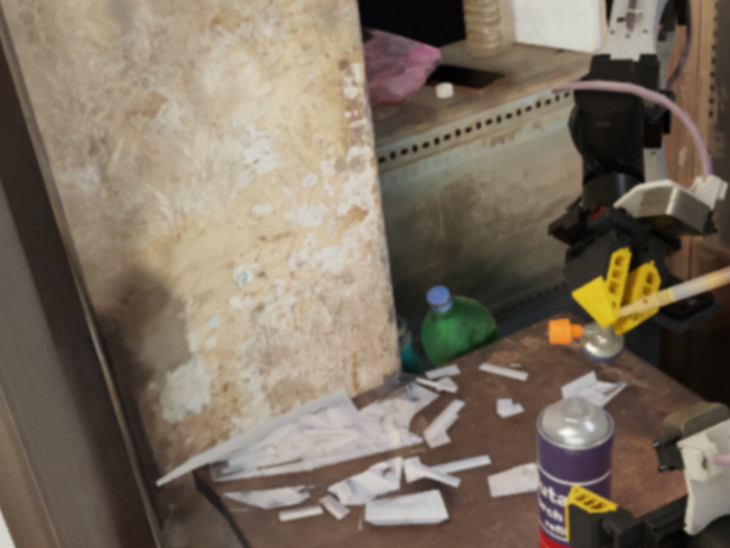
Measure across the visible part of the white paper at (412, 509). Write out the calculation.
Real size ≈ 7.9 cm
Edge pixels: (365, 518), (443, 504)
Apparent size = √((443 - 365)² + (518 - 504)²) = 79 px
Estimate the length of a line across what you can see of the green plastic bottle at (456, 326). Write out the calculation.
Real size ≈ 9.4 cm
Edge pixels: (422, 342), (489, 312)
Apparent size = √((489 - 422)² + (342 - 312)²) = 73 px
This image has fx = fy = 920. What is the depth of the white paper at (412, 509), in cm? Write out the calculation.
Distance = focal length × real size / apparent size = 920 × 7.9 / 79 = 92.0 cm
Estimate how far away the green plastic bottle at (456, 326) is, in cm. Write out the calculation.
Distance = focal length × real size / apparent size = 920 × 9.4 / 73 = 118.5 cm
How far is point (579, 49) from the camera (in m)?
1.46
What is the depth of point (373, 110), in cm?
133.3
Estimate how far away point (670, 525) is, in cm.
63.4
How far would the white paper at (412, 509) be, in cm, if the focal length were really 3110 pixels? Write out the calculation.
Distance = focal length × real size / apparent size = 3110 × 7.9 / 79 = 311.0 cm
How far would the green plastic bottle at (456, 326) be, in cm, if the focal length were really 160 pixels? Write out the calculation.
Distance = focal length × real size / apparent size = 160 × 9.4 / 73 = 20.6 cm
